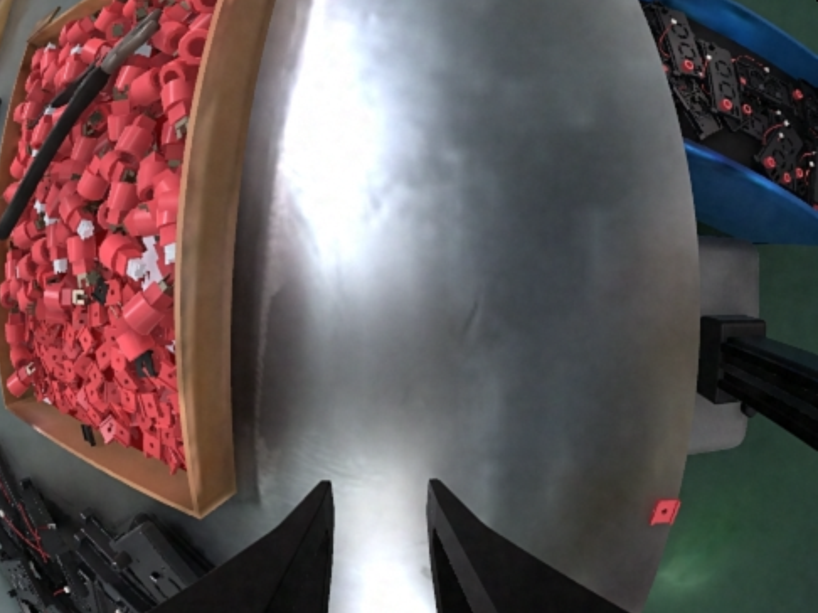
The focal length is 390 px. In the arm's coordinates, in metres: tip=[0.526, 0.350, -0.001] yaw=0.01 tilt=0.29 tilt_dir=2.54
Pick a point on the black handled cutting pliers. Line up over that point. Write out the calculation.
Black handled cutting pliers: pixel (91, 86)
Going straight down, the gripper lands at: (411, 422)
Error right in the picture ≈ -0.153 m
Error up in the picture ≈ 0.174 m
Picture right, in the arm's axes = (cos(yaw), sin(yaw)) = (cos(0.01), sin(0.01)) = (1.000, 0.010)
Picture up, in the arm's axes = (-sin(yaw), cos(yaw)) = (-0.010, 1.000)
Move = error right × picture right + error up × picture up = -0.153 × (1.000, 0.010) + 0.174 × (-0.010, 1.000) = (-0.155, 0.172) m
New position = tip + move = (0.526, 0.350) + (-0.155, 0.172) = (0.371, 0.522) m
Distance to move = √((-0.155)² + 0.172²) = 0.232 m
Lined up before moving (within 0.02 m)? 0.232 ≥ 0.02, so no
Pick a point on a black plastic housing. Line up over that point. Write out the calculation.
Black plastic housing: pixel (137, 548)
Going straight down, the gripper lands at: (411, 422)
Error right in the picture ≈ -0.176 m
Error up in the picture ≈ -0.101 m
Picture right, in the arm's axes = (cos(yaw), sin(yaw)) = (cos(0.01), sin(0.01)) = (1.000, 0.010)
Picture up, in the arm's axes = (-sin(yaw), cos(yaw)) = (-0.010, 1.000)
Move = error right × picture right + error up × picture up = -0.176 × (1.000, 0.010) + (-0.101) × (-0.010, 1.000) = (-0.175, -0.103) m
New position = tip + move = (0.526, 0.350) + (-0.175, -0.103) = (0.351, 0.247) m
Distance to move = √((-0.175)² + (-0.103)²) = 0.203 m
Lined up before moving (within 0.02 m)? 0.203 ≥ 0.02, so no
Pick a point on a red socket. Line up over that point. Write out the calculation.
Red socket: pixel (148, 91)
Going straight down, the gripper lands at: (411, 422)
Error right in the picture ≈ -0.120 m
Error up in the picture ≈ 0.161 m
Picture right, in the arm's axes = (cos(yaw), sin(yaw)) = (cos(0.01), sin(0.01)) = (1.000, 0.010)
Picture up, in the arm's axes = (-sin(yaw), cos(yaw)) = (-0.010, 1.000)
Move = error right × picture right + error up × picture up = -0.120 × (1.000, 0.010) + 0.161 × (-0.010, 1.000) = (-0.122, 0.160) m
New position = tip + move = (0.526, 0.350) + (-0.122, 0.160) = (0.404, 0.510) m
Distance to move = √((-0.122)² + 0.160²) = 0.201 m
Lined up before moving (within 0.02 m)? 0.201 ≥ 0.02, so no
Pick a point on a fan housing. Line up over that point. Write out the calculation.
Fan housing: pixel (56, 546)
Going straight down, the gripper lands at: (411, 422)
Error right in the picture ≈ -0.297 m
Error up in the picture ≈ -0.141 m
Picture right, in the arm's axes = (cos(yaw), sin(yaw)) = (cos(0.01), sin(0.01)) = (1.000, 0.010)
Picture up, in the arm's axes = (-sin(yaw), cos(yaw)) = (-0.010, 1.000)
Move = error right × picture right + error up × picture up = -0.297 × (1.000, 0.010) + (-0.141) × (-0.010, 1.000) = (-0.296, -0.144) m
New position = tip + move = (0.526, 0.350) + (-0.296, -0.144) = (0.230, 0.206) m
Distance to move = √((-0.296)² + (-0.144)²) = 0.329 m
Lined up before moving (within 0.02 m)? 0.329 ≥ 0.02, so no
